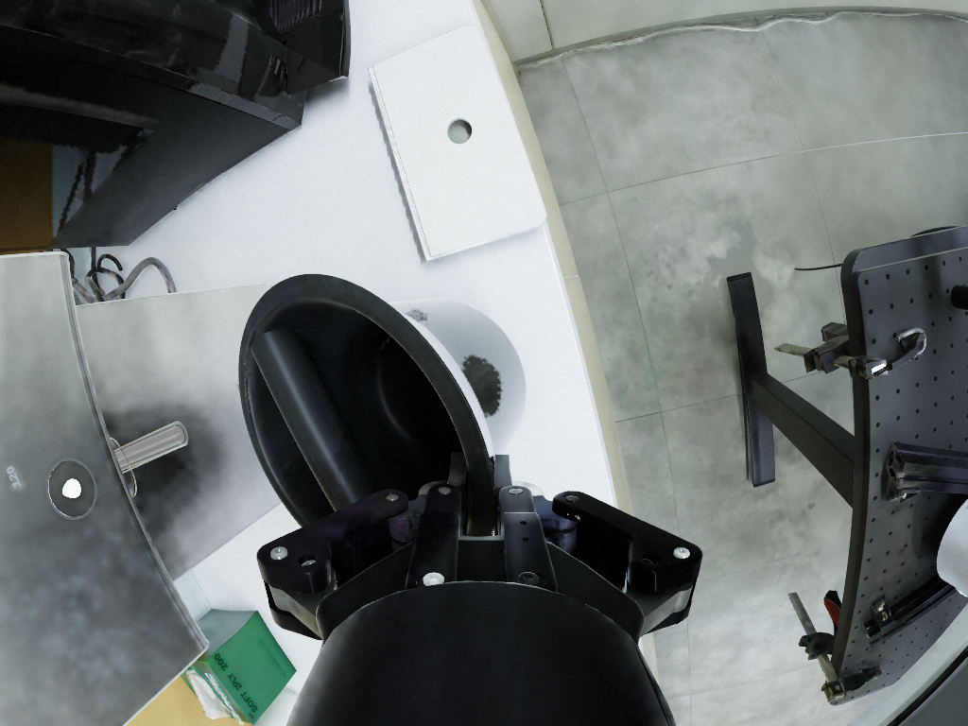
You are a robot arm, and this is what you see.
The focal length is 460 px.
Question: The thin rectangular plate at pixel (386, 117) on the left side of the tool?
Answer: yes

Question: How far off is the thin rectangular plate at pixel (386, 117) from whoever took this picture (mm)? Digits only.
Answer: 323

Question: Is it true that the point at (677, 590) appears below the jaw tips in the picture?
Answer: yes

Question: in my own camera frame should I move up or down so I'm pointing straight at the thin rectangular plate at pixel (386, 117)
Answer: up

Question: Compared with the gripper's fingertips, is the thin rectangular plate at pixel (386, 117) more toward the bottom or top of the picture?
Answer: top

